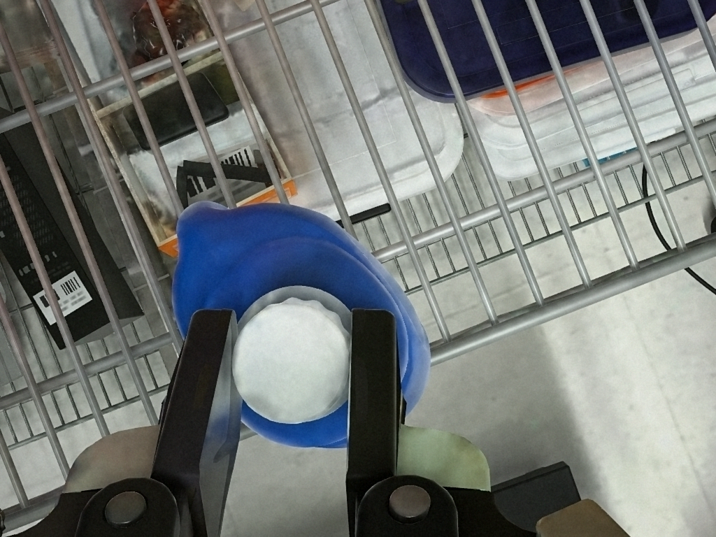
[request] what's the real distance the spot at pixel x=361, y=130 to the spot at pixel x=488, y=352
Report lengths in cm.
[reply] It comes to 77.3 cm.
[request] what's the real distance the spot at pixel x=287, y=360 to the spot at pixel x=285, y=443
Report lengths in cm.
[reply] It comes to 3.7 cm.
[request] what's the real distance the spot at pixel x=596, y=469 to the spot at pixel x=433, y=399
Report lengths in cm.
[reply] It comes to 24.4 cm.
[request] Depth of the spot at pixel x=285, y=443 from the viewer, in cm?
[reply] About 14.7 cm from the camera.
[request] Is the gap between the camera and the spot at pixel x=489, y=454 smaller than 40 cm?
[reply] no
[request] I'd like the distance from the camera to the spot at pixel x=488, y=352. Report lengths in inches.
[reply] The camera is 40.4 in from the spot at pixel x=488, y=352.
